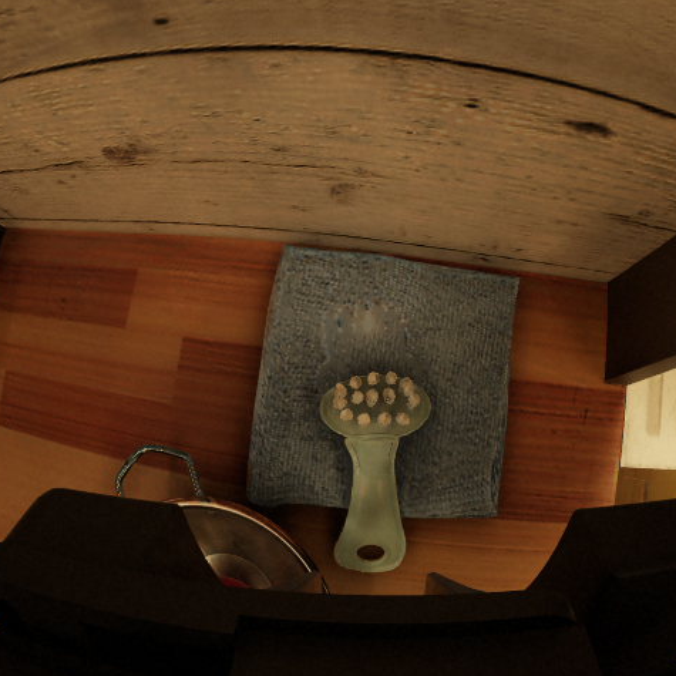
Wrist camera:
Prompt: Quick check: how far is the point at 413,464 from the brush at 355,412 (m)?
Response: 0.032m

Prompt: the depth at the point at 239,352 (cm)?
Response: 20.2cm

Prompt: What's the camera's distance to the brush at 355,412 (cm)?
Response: 17.3cm

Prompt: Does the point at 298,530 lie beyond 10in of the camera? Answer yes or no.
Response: no

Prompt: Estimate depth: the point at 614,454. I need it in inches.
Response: 7.1in

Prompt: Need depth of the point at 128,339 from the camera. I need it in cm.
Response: 20.8cm

